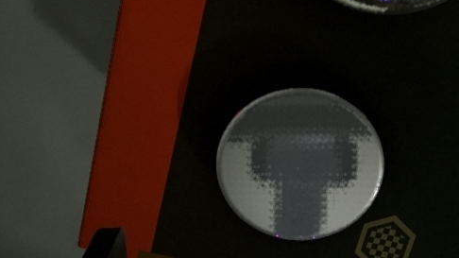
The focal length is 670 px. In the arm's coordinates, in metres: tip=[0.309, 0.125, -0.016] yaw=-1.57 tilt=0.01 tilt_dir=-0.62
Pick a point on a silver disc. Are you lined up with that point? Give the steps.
Silver disc: at (327, 140)
Where the gripper would land: (298, 129)
Gap right in the image ≈ 0.011 m
Gap up in the image ≈ -0.004 m
Image right, in the arm's axes = (cos(yaw), sin(yaw)) = (cos(-1.57), sin(-1.57)) = (0.001, -1.000)
Image up, in the arm's axes = (-sin(yaw), cos(yaw)) = (1.000, 0.001)
Move = gap right × image right + gap up × image up = 0.011 × (0.001, -1.000) + (-0.004) × (1.000, 0.001) = (-0.004, -0.011) m
New position = tip + move = (0.309, 0.125) + (-0.004, -0.011) = (0.305, 0.114) m
Length of the move = √((-0.004)² + (-0.011)²) = 0.012 m
Lined up (within 0.02 m)? 0.012 < 0.02, so yes
